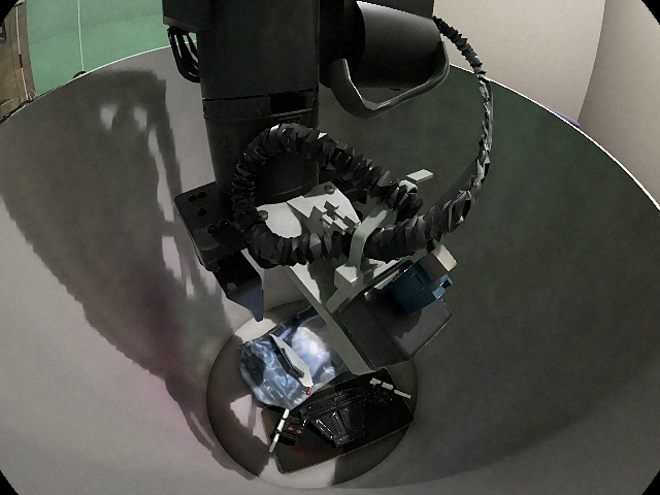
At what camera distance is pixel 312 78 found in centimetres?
10.4

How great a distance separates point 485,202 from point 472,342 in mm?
118

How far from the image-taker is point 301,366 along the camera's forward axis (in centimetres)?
26.5

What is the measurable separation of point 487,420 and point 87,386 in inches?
8.24

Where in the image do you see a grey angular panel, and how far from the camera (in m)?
(293, 358), 0.270 m

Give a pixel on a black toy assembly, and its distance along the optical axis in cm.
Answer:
[345, 398], 25.4 cm

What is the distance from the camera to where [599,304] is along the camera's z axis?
0.257 ft

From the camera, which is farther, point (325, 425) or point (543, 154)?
point (325, 425)

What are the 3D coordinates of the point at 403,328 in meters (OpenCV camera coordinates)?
(0.024, 0.027, 0.086)

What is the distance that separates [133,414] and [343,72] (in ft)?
0.68

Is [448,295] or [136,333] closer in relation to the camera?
[136,333]

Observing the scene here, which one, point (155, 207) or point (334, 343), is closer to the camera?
point (334, 343)

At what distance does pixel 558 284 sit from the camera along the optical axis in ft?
0.39

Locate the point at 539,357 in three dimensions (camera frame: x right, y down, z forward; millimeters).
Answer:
(113, 59, 109)

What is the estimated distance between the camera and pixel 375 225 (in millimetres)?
77

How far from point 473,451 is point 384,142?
0.791 ft

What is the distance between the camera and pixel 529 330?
13.3cm

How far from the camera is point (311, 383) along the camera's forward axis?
0.870 ft

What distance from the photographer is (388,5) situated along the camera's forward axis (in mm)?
98
